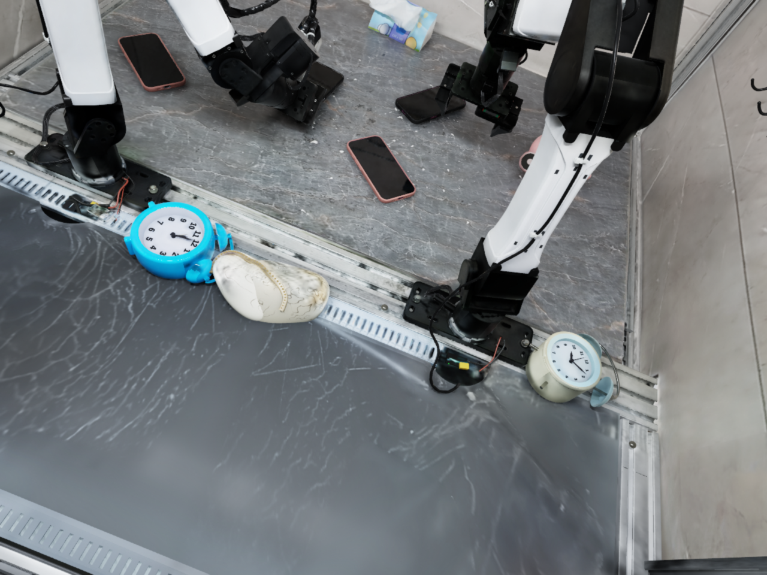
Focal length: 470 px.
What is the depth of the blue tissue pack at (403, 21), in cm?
106.4
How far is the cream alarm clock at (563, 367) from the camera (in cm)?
71.3
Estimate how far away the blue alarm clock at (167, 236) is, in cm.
62.5
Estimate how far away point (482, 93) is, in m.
0.744
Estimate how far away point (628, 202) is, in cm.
97.0
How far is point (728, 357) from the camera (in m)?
0.629
